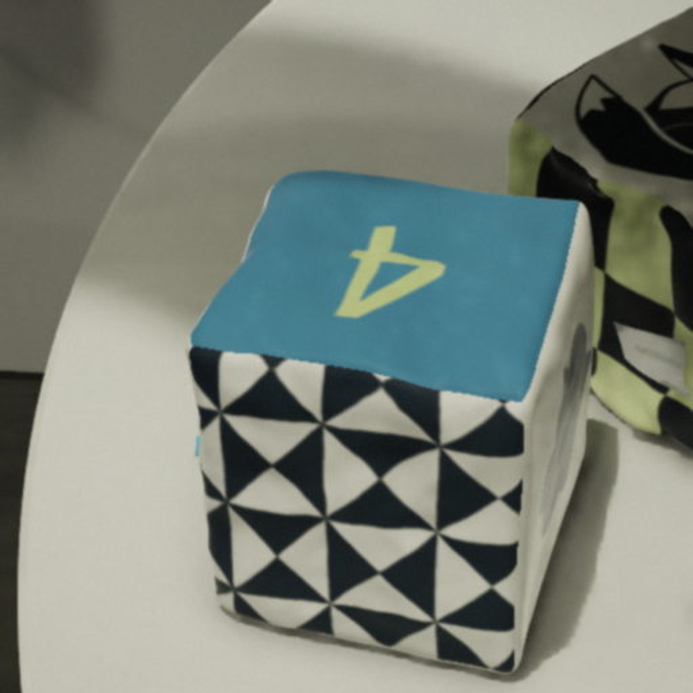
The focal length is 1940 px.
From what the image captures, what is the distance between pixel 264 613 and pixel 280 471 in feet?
0.155

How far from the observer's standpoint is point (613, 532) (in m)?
0.485

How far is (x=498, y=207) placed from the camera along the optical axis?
0.455 metres

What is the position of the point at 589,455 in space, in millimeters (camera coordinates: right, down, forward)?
(64, 29, 508)

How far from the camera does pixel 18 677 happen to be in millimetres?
1427

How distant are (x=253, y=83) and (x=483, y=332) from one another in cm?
26.7

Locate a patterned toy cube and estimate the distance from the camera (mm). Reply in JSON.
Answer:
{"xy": [339, 440], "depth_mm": 418}

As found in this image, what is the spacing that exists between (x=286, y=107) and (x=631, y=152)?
0.636ft

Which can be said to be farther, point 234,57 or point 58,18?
point 58,18

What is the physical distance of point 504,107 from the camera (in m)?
0.643

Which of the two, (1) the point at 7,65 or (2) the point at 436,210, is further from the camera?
(1) the point at 7,65

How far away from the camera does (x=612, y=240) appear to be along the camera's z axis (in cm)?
48.8

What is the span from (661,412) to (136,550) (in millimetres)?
140

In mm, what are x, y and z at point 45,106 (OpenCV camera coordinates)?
(-236, -188, 1514)

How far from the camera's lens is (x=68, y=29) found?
146.8cm

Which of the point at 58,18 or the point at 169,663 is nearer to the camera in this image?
the point at 169,663

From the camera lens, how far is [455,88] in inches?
25.73

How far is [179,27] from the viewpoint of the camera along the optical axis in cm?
145.5
